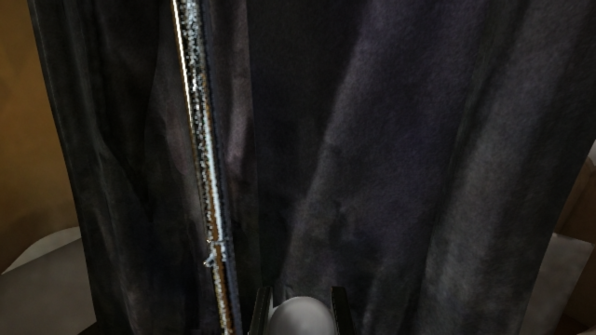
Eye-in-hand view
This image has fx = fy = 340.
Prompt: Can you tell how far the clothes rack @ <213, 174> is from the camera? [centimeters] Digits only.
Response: 26.5

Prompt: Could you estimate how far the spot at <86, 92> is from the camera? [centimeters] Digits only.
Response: 37.5

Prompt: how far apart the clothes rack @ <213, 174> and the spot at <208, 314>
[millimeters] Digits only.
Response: 395

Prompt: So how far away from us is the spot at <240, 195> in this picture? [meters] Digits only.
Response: 0.379

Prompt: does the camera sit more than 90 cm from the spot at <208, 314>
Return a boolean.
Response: False

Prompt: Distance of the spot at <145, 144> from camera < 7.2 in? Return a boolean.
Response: False

